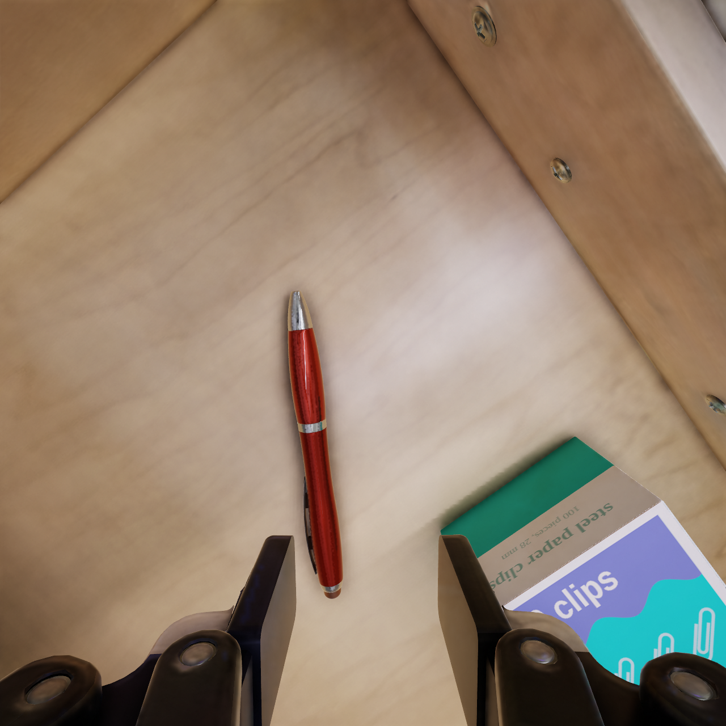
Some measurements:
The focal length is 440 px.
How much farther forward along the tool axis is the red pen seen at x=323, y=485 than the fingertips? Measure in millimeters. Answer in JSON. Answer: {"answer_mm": 70}
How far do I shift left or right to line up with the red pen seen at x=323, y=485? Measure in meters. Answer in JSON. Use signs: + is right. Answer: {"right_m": -0.017}
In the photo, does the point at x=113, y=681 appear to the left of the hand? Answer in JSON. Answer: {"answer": true}
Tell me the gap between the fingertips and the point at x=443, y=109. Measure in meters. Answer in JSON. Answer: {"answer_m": 0.162}
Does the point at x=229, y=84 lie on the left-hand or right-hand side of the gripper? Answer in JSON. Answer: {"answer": "left"}
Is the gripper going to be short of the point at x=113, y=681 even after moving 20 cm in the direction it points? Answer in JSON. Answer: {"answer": false}
